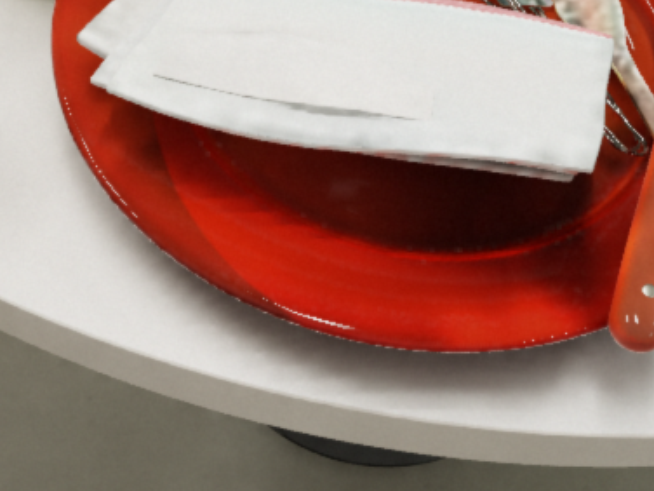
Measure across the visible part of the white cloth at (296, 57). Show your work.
Physical size: about 16.5 cm
Edges: (92, 19), (605, 116)
Size in the image = sqrt((605 - 92)^2 + (116 - 19)^2) = 522 px
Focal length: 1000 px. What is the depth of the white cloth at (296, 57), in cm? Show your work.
Distance from the camera = focal length * physical size / size in the image = 1000 * 16.5 / 522 = 31.6 cm
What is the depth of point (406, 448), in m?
0.323
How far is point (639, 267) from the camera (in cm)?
30.1
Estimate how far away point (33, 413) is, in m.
1.046
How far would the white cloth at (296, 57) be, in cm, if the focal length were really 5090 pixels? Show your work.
Distance from the camera = focal length * physical size / size in the image = 5090 * 16.5 / 522 = 160.9 cm
